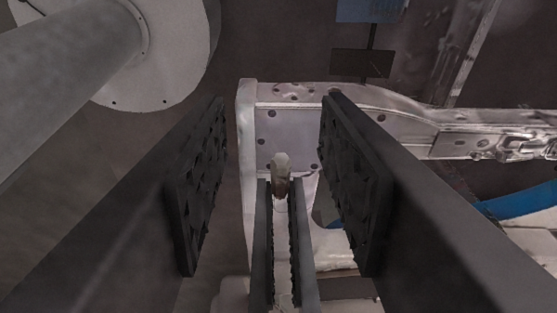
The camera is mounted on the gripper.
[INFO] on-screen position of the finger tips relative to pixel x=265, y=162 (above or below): above
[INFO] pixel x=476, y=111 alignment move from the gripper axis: 213 millimeters right, 55 millimeters down
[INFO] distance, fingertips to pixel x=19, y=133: 426 millimeters
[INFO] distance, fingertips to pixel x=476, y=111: 290 millimeters
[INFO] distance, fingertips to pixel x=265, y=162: 217 millimeters
